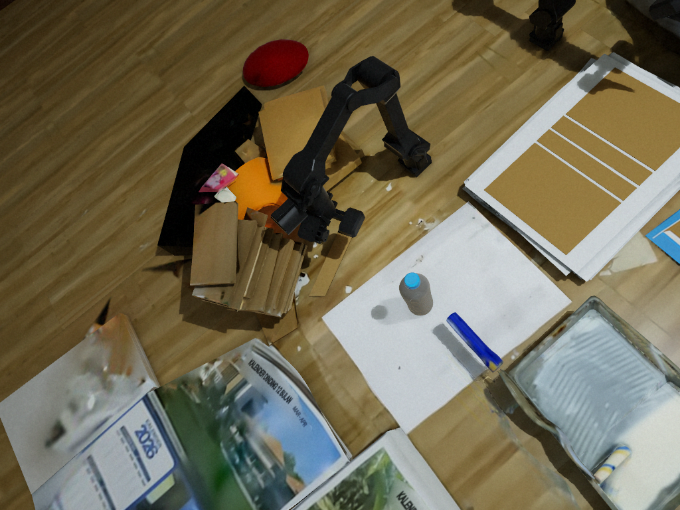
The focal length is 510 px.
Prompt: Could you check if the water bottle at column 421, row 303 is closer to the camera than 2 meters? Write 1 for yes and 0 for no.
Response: 1

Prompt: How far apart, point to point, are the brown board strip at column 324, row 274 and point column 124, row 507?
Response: 0.73 meters

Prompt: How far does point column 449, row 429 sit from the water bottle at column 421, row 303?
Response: 0.29 meters

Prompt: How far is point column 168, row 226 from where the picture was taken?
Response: 1.41 meters

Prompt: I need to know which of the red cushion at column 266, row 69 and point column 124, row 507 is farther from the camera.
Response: The red cushion at column 266, row 69

